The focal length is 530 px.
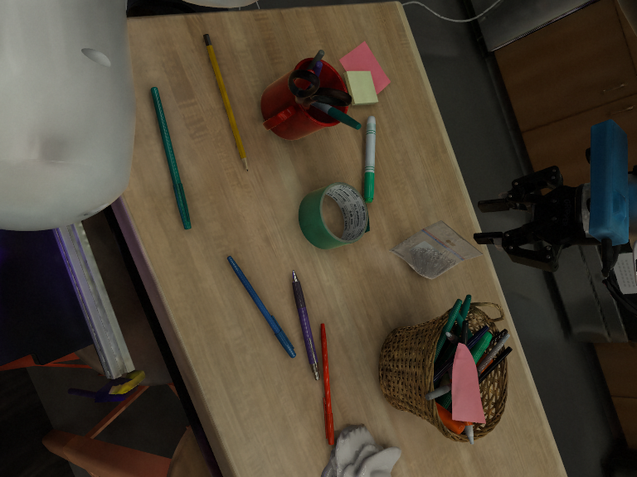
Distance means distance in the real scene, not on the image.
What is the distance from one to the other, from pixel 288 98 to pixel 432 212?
0.351 m

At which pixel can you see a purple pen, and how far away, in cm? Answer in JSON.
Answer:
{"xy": [307, 327], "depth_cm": 67.3}

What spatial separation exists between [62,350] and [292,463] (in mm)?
295

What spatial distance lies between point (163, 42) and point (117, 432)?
3.843 ft

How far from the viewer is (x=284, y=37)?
2.435ft

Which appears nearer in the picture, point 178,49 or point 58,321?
point 58,321

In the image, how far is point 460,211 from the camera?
930 millimetres

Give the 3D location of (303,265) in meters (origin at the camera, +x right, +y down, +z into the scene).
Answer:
(-0.019, 0.036, 0.699)

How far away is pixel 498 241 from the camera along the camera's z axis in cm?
67.4

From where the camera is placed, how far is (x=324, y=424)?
2.224 feet

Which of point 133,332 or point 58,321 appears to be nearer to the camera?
point 58,321

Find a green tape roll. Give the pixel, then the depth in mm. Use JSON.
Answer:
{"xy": [313, 210], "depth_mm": 679}

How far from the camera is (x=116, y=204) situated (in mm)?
579

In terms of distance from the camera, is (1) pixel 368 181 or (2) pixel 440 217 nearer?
(1) pixel 368 181

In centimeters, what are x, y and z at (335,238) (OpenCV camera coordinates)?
(2.2, -0.1, 67.6)

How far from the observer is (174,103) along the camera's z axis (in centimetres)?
62.1

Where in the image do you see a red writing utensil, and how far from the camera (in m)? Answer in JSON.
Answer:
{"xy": [329, 421], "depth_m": 0.673}

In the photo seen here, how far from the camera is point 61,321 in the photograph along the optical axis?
0.584 m

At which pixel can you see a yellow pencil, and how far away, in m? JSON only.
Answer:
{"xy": [208, 46], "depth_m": 0.655}

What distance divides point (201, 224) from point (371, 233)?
0.892ft

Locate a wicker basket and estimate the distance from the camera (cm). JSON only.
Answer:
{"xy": [395, 380], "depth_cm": 70.9}

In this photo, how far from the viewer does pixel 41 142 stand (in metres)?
0.230
